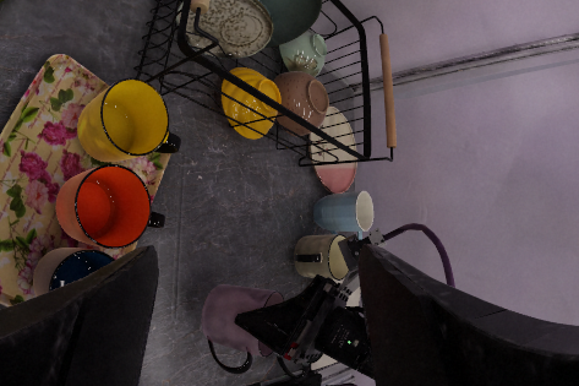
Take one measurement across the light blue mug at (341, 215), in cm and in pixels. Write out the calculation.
Physical size ≈ 12.7 cm
Opposite edges: (313, 215), (373, 215)
Size in the image = 373 − 313 = 60 px
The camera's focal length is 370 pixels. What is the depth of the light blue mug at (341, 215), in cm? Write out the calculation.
Distance = focal length × physical size ÷ size in the image = 370 × 12.7 ÷ 60 = 78.3 cm
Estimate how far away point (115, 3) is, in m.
0.476
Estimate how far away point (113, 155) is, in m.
0.393
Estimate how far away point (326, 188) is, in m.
0.805
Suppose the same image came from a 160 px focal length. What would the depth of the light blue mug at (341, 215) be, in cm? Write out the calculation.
Distance = focal length × physical size ÷ size in the image = 160 × 12.7 ÷ 60 = 33.9 cm
